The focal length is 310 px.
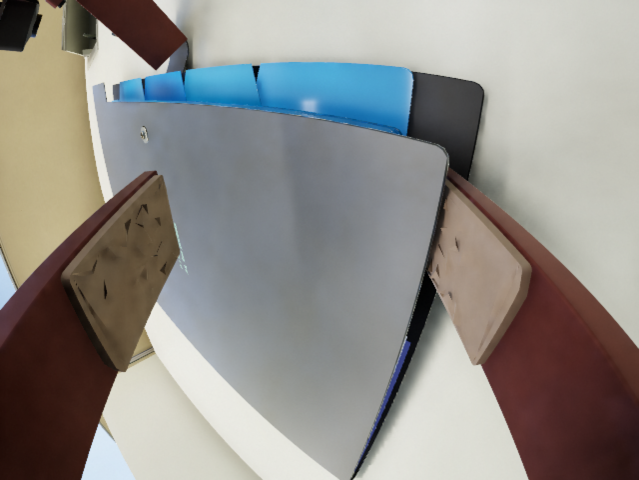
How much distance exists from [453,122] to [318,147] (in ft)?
0.115

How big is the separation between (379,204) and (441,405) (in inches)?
3.48

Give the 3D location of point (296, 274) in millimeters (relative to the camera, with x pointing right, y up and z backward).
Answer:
(-8, -11, -103)

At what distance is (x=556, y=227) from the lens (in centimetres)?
6.1

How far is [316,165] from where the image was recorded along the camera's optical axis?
78 millimetres

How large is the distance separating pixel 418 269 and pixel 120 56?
13.61 inches

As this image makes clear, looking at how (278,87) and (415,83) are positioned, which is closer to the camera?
(415,83)

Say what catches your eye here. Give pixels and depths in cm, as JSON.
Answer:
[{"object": "grey folder", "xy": [307, 150], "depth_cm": 7.8}]

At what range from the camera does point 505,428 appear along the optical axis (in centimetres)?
8.6

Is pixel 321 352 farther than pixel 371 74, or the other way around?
pixel 321 352

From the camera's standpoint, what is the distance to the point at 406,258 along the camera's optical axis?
0.231ft

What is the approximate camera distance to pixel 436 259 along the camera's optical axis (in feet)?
0.215

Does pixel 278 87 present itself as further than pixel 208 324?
No

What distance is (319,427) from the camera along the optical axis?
0.151 m

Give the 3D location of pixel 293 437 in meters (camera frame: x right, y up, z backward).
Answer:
(-0.019, -0.141, -0.193)

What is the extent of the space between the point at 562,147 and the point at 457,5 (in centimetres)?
4.3

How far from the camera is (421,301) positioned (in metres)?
0.095

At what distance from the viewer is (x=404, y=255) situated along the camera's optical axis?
0.231 feet
